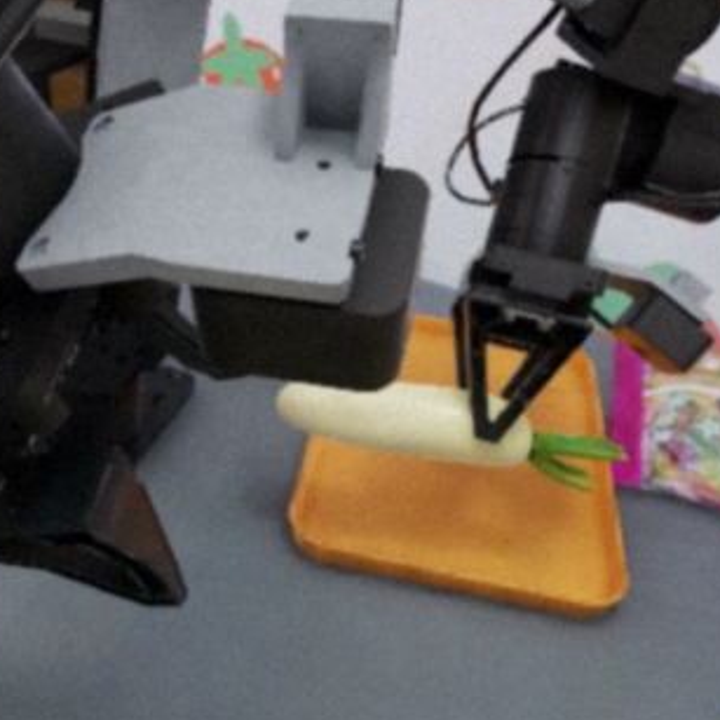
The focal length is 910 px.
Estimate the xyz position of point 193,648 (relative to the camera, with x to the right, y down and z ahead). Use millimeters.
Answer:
(-94, 164, 494)

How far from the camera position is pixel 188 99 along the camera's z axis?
19.3cm

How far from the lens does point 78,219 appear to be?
179 millimetres

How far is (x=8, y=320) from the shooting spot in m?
0.183

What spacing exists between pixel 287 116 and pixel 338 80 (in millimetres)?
12

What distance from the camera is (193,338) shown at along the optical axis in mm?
293

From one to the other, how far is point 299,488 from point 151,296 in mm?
400

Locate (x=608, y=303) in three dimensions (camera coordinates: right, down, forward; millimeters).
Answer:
(234, -51, 928)

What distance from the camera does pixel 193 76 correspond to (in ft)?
1.558

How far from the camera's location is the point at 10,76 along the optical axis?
18.2 centimetres

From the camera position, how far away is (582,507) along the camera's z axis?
2.139 ft

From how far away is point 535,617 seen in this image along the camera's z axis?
56.1 centimetres

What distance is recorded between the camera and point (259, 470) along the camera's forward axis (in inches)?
24.97

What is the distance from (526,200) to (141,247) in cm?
38.5

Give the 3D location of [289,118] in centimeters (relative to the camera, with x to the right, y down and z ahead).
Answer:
(-1.4, -4.6, 17.7)
